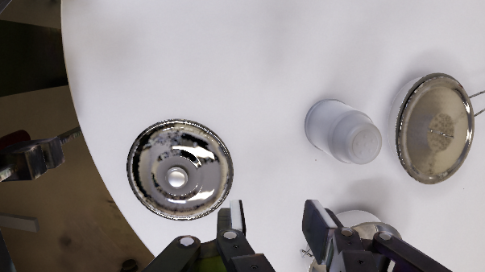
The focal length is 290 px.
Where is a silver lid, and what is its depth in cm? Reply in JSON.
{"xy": [167, 154], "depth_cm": 24.1}
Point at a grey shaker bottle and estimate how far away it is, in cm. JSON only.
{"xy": [341, 136], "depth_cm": 17.5}
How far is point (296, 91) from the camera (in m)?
0.231
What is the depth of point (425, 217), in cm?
25.8
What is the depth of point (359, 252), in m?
0.096
